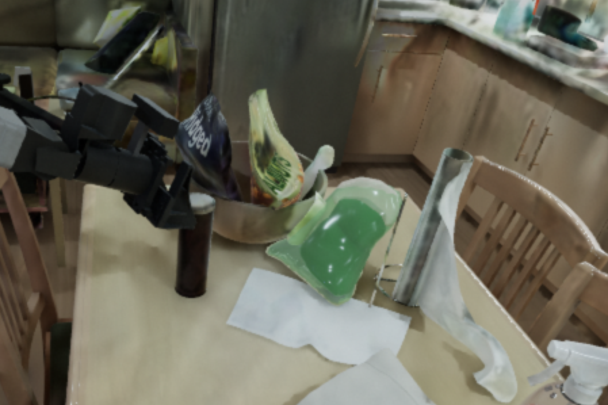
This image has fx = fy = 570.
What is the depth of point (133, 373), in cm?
80.0
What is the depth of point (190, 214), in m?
0.84
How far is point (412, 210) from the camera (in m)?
1.29
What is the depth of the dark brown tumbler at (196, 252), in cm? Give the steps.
Actual span ≈ 5.3 cm
Endpoints: (177, 251), (209, 254)
Span in pixels = √((209 − 177)² + (254 − 251)²) = 32 px
Distance from the camera = focal length × actual span / span in pixels = 570 × 5.3 / 32 = 94.4 cm
